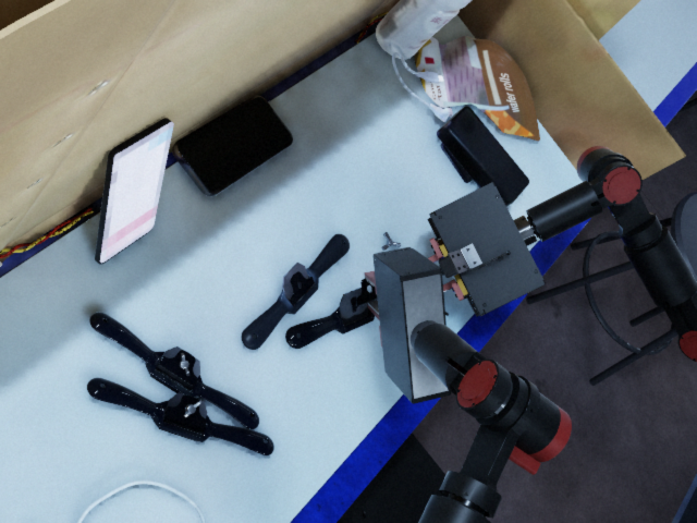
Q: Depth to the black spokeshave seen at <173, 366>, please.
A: 0.964 meters
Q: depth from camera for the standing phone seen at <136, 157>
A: 0.880 meters
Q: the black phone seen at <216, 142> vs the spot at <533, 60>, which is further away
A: The spot at <533, 60>
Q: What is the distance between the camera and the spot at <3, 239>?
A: 0.863 meters
